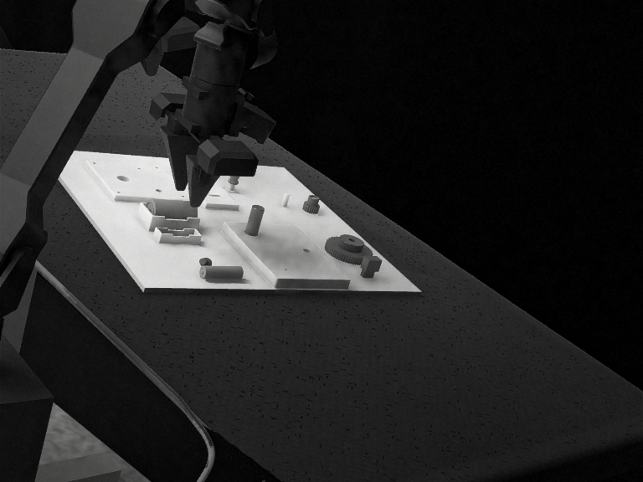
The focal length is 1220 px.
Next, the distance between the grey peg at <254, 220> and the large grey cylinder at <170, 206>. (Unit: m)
0.10 meters

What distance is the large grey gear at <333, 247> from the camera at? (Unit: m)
1.57 meters

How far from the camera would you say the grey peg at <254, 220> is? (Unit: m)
1.51 meters

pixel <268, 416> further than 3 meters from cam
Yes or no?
No

